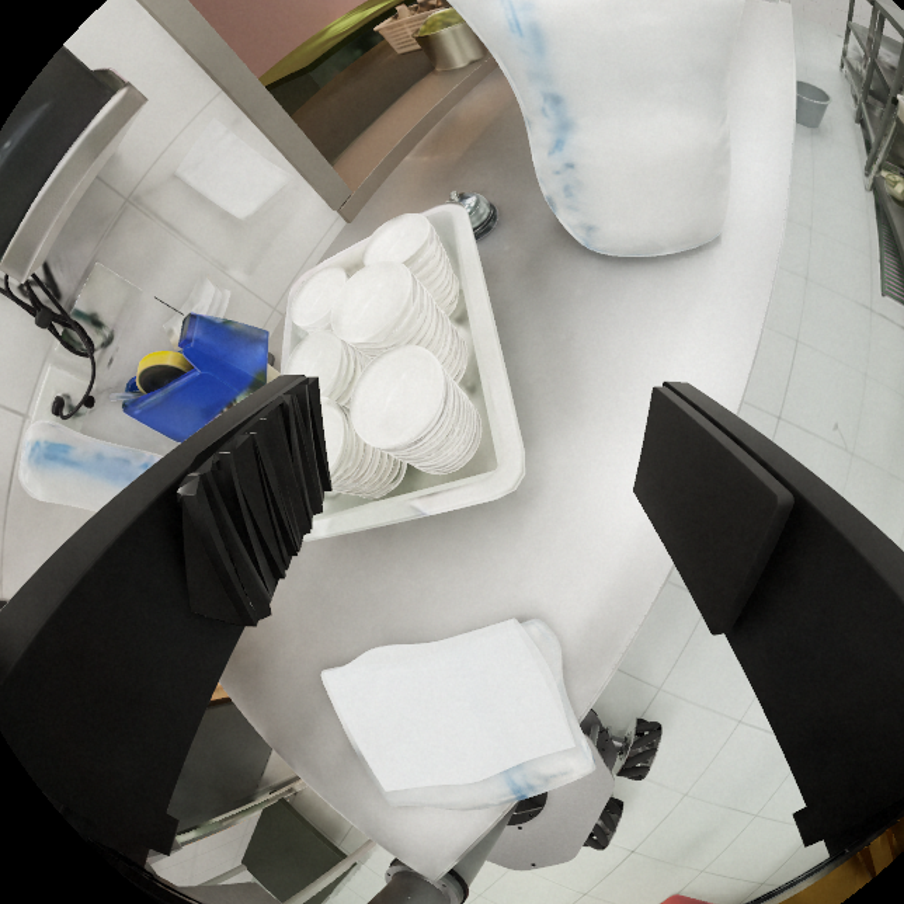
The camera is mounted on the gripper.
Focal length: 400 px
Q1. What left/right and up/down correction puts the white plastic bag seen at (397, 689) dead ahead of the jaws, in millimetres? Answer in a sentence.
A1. Along its own axes, the gripper should go toward the white plastic bag seen at (397, 689) by 92 mm to the left and 333 mm down.

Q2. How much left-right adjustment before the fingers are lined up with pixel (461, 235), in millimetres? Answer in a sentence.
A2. To be in line with pixel (461, 235), the fingertips should slide 21 mm to the left.

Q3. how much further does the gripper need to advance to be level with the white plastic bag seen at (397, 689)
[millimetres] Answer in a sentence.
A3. The axial distance from the jaws to the white plastic bag seen at (397, 689) is 124 mm.

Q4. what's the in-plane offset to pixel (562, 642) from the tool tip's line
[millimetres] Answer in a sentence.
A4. To line the gripper up with pixel (562, 642), it should move 64 mm to the right and 266 mm down.

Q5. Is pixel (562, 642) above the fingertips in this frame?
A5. No.

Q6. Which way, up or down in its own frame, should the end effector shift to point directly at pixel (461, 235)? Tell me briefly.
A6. The gripper should go up.

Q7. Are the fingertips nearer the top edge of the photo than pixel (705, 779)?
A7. Yes.

